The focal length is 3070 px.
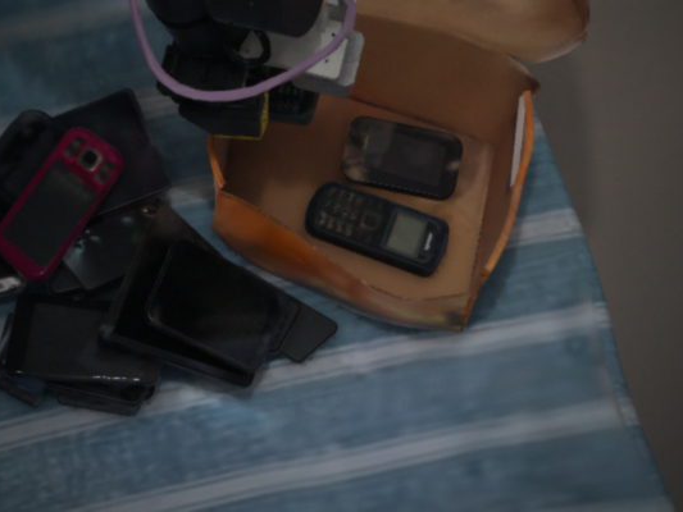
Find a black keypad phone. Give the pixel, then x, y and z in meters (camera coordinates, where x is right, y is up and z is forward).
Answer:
[335,214], at (-0.005, 0.030, 2.246)

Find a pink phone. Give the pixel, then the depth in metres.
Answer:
[41,219], 2.184 metres

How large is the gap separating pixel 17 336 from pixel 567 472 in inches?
16.00

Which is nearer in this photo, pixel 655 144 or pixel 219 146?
pixel 219 146

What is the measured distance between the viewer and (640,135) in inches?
111.69

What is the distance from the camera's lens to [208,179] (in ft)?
7.444

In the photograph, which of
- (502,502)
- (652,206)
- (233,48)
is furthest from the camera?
(652,206)

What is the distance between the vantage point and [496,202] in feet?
7.352

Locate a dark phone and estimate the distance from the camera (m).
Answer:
(50,350), 2.178 m

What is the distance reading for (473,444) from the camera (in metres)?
2.215

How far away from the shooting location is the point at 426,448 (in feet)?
7.255

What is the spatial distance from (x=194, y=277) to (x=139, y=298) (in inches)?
1.66

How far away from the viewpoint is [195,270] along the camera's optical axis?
218.8 centimetres

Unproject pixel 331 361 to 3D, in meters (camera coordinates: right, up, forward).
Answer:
(-0.007, -0.077, 2.229)

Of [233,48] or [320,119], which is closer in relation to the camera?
[233,48]

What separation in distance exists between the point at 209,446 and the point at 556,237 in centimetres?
30.5

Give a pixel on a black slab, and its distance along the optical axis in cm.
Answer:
[122,334], 217.0 cm

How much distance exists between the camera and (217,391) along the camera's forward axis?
2.214 metres

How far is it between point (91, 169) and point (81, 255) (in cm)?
6.2

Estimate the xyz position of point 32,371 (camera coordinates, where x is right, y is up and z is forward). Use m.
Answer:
(-0.218, -0.082, 2.171)

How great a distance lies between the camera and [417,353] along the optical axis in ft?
7.337
